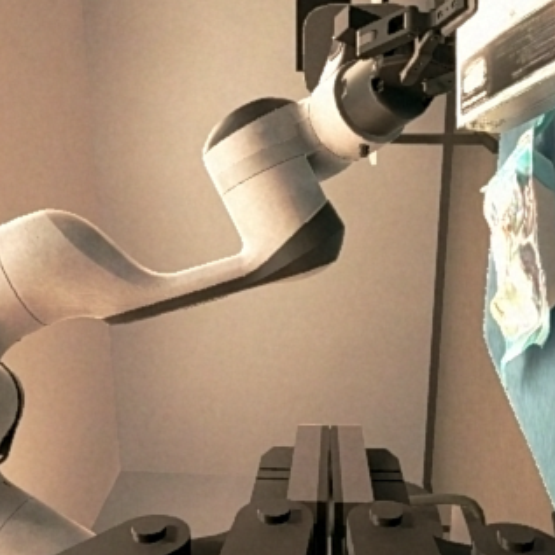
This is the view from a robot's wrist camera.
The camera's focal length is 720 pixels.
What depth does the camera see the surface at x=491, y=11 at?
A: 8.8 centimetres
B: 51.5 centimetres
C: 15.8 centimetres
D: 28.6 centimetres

B: 51.5 centimetres

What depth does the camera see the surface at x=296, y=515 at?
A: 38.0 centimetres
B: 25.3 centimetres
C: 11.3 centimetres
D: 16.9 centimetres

C: 11.3 centimetres

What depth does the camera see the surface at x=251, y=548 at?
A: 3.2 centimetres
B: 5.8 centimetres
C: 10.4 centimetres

C: 10.4 centimetres

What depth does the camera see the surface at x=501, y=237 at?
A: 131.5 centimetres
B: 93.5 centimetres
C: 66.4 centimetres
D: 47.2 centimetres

C: 66.4 centimetres

